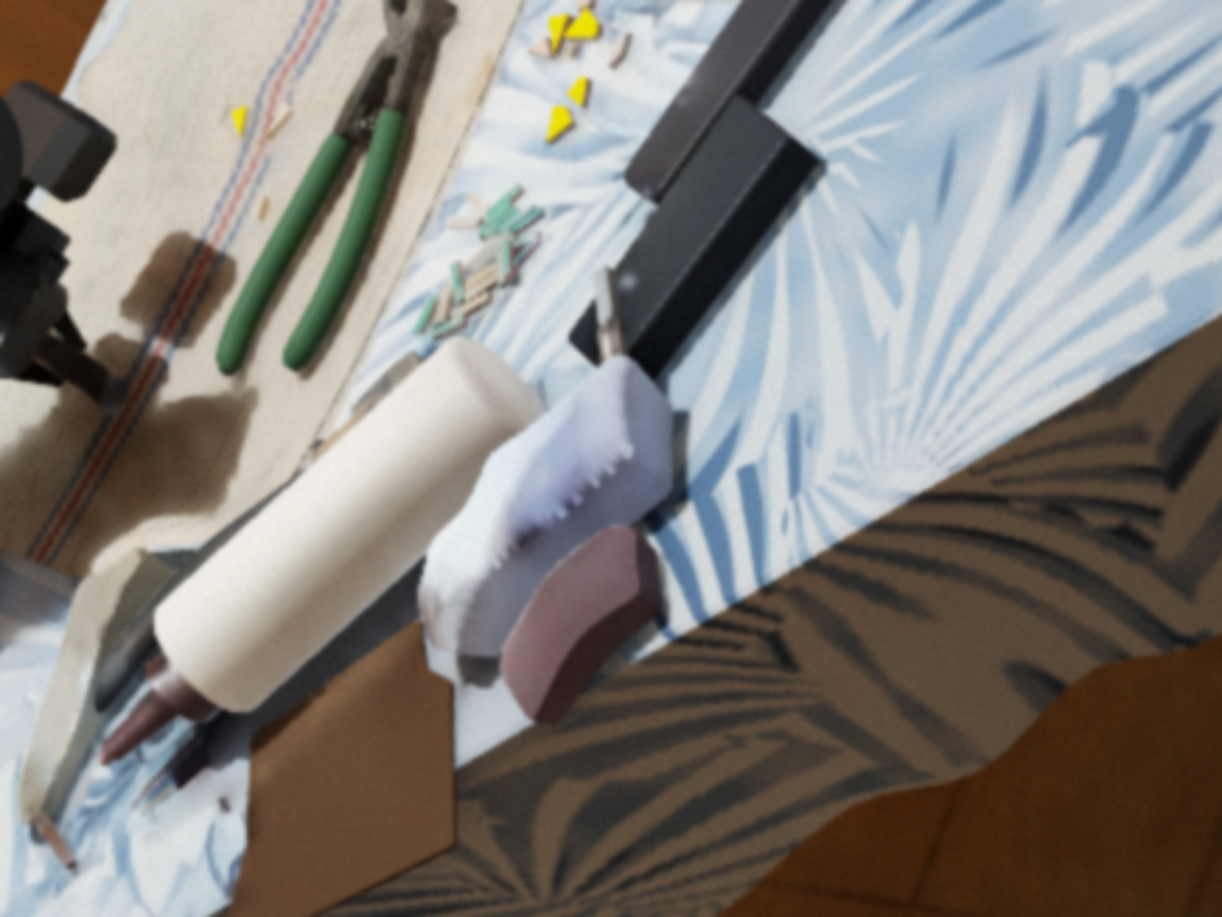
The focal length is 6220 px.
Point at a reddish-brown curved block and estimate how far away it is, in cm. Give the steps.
Position in the image: (578, 621)
Edge pixels: (510, 695), (649, 542)
Apparent size = sqrt((649 - 510)^2 + (695 - 542)^2) = 207 px
Actual size ≈ 8.3 cm
Depth = focal length * actual size / apparent size = 6220 * 8.3 / 207 = 249.4 cm
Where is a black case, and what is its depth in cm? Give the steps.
Position in the image: (674, 273)
Edge pixels: (625, 332), (779, 126)
Apparent size = sqrt((779 - 625)^2 + (332 - 126)^2) = 257 px
Actual size ≈ 10.6 cm
Depth = focal length * actual size / apparent size = 6220 * 10.6 / 257 = 256.5 cm
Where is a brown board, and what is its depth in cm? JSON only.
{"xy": [332, 811], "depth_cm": 257.1}
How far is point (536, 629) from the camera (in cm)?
250.1
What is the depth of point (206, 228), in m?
2.85
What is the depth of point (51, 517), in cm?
281.8
